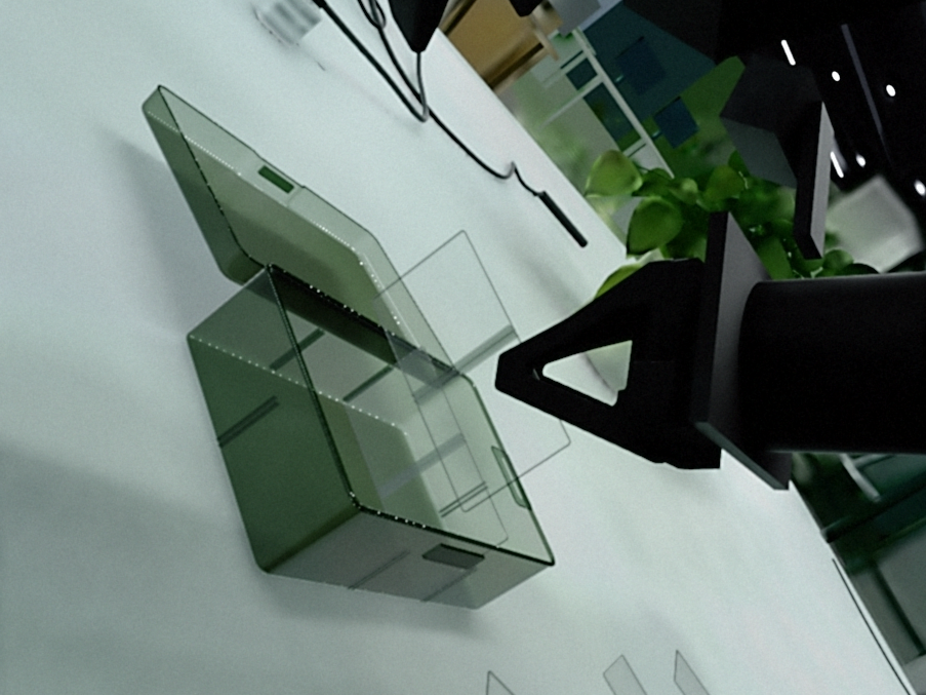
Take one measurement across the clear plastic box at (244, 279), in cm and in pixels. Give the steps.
True span ≈ 25.3 cm
Edge pixels: (141, 104), (436, 603)
Apparent span = √((436 - 141)² + (603 - 104)²) = 580 px
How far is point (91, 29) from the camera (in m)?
0.478
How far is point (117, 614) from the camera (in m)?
0.281
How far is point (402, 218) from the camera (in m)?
0.756
